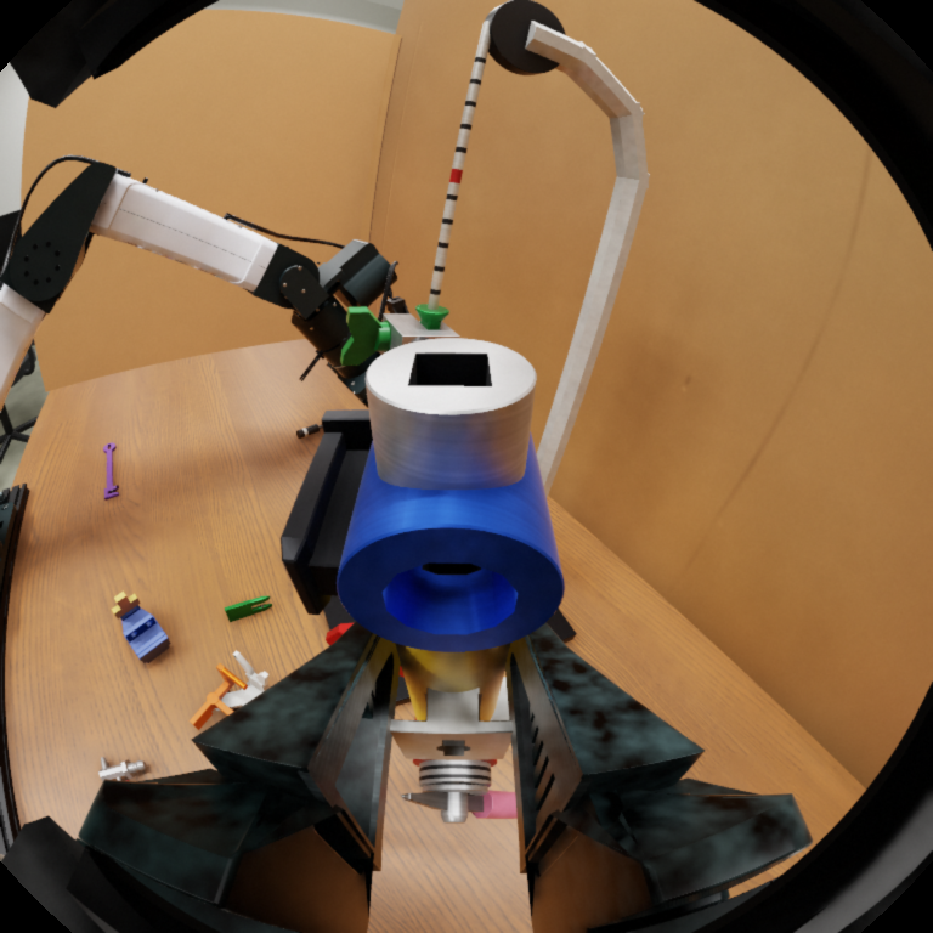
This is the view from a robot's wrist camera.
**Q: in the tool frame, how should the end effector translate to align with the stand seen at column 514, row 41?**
30 mm to the right; 221 mm up

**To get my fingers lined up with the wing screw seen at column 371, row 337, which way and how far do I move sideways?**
52 mm to the left

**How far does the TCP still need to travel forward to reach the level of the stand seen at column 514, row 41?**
approx. 147 mm

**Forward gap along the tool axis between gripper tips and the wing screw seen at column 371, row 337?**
approx. 173 mm

